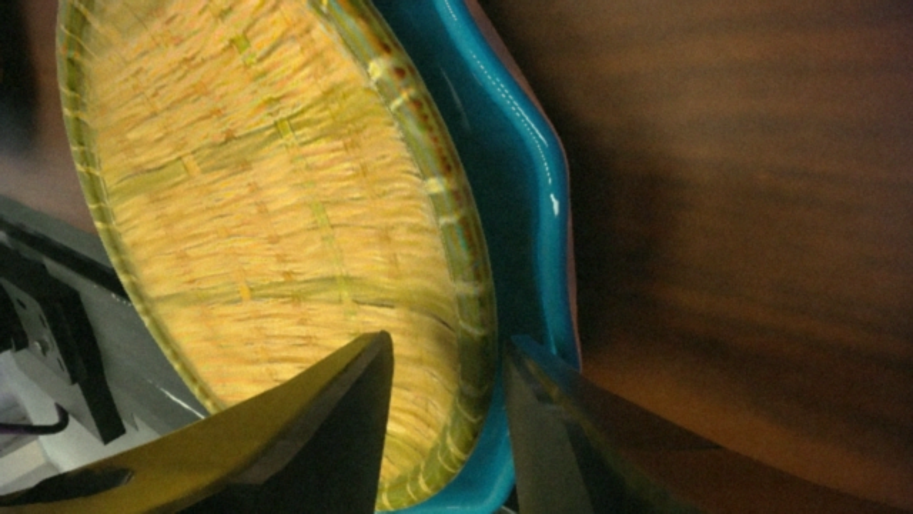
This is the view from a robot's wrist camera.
For the next grasp on the point at [728, 104], shift left or shift right?

right

gap between jaw tips and the point at [519, 182]?

3.6 cm

In order to align with the point at [504, 150], should the arm translate left or right?

right

find the forward offset of the point at [504, 150] from the fingertips along the gripper's axis

3.0 cm

At what distance from the camera does the point at [728, 104] appear?

9.4 cm

